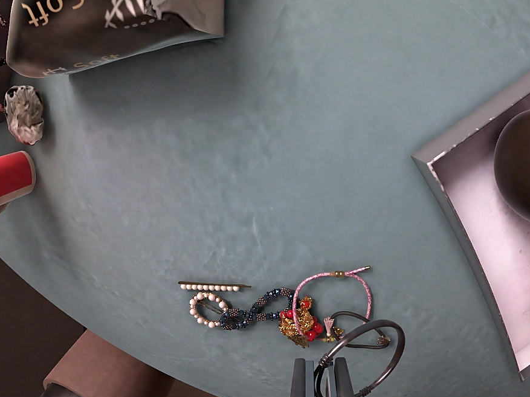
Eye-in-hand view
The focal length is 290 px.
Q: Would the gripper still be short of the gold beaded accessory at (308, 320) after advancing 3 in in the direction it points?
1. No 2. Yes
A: 2
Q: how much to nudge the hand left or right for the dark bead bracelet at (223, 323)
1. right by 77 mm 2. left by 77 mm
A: 2
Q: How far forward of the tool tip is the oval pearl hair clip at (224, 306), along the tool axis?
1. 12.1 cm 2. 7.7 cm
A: 1
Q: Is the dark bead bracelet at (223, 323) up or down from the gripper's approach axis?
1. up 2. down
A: 2
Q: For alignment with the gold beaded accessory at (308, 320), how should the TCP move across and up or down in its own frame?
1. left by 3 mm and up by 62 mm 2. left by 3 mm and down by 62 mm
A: 2
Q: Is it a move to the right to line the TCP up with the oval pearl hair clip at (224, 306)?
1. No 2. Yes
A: 1
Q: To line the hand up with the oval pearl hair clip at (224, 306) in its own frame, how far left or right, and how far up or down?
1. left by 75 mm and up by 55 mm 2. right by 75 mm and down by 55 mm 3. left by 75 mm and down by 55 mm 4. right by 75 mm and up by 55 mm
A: 3
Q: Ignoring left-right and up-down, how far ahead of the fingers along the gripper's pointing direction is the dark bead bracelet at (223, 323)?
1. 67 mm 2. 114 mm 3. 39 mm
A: 2
